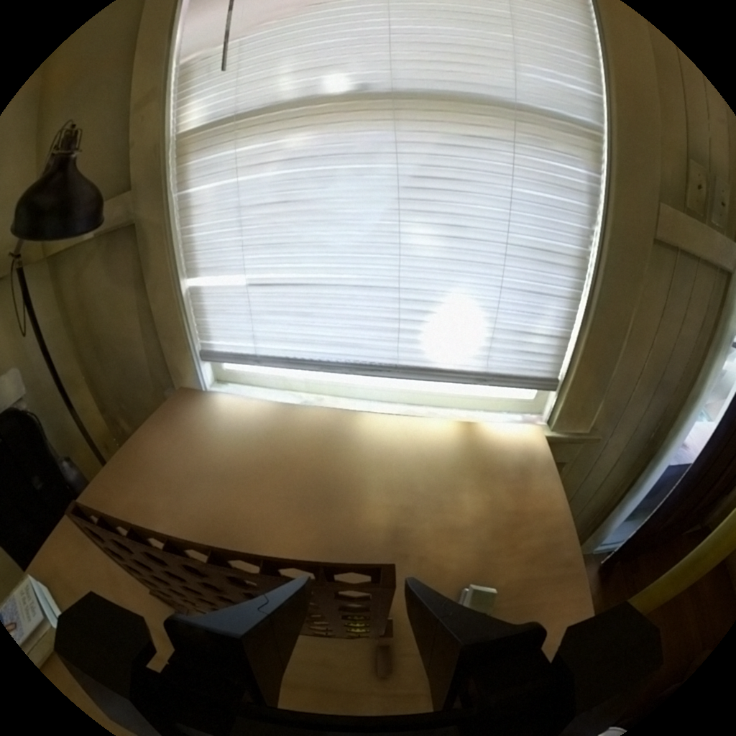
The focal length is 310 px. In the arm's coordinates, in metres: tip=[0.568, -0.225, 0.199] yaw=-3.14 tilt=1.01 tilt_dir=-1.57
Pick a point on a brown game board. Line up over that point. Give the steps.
Brown game board: at (216, 581)
Going straight down, the gripper lands at: (363, 646)
Gap right in the picture ≈ -0.095 m
Gap up in the picture ≈ 0.004 m
Picture right, in the arm's axes = (cos(yaw), sin(yaw)) = (cos(-3.14), sin(-3.14)) = (-1.000, -0.002)
Picture up, in the arm's axes = (-sin(yaw), cos(yaw)) = (0.002, -1.000)
Move = gap right * picture right + gap up * picture up = -0.095 * (-1.000, -0.002) + 0.004 * (0.002, -1.000) = (0.095, -0.004) m
New position = tip + move = (0.568, -0.225) + (0.095, -0.004) = (0.663, -0.229) m
Length of the move = sqrt(0.095^2 + (-0.004)^2) = 0.095 m
Lined up already (within 0.02 m)? 0.095 >= 0.02, so no
